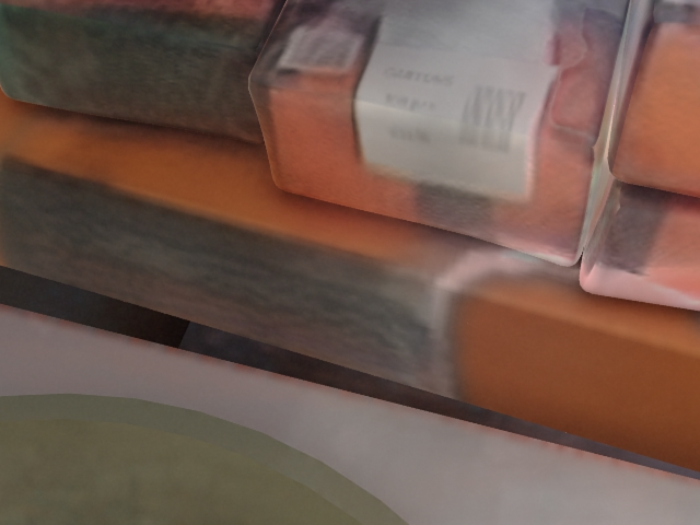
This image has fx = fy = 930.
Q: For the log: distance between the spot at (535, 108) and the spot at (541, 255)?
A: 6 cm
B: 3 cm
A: A
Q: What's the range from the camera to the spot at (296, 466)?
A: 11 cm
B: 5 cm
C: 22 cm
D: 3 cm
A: C
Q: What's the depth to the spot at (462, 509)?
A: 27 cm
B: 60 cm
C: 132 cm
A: A
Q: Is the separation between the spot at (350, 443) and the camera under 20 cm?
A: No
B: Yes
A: A
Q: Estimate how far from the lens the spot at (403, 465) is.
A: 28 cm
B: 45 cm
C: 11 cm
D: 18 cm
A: A
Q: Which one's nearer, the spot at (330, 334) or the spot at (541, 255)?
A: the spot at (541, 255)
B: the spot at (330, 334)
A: A
